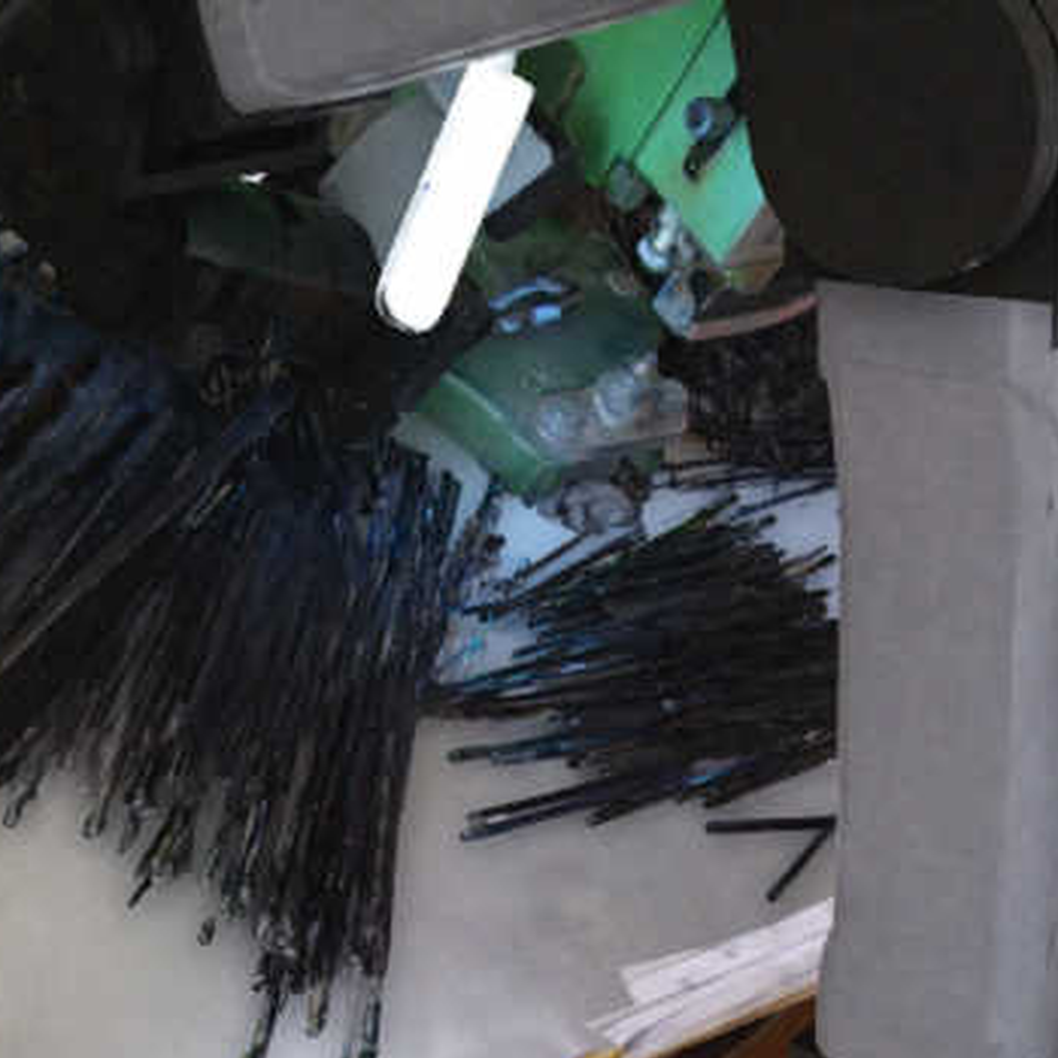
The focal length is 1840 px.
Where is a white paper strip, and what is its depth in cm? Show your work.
Pixel: (738, 986)
Endpoints: (701, 949), (733, 1019)
Apparent size = sqrt((733 - 701)**2 + (1019 - 949)**2) = 77 px
Actual size ~ 2.6 cm
Depth = focal length * actual size / apparent size = 1840 * 2.6 / 77 = 62.1 cm
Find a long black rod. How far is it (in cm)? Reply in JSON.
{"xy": [174, 498], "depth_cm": 62.1}
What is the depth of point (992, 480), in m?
0.377
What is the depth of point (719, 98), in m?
0.606
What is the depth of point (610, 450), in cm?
72.7
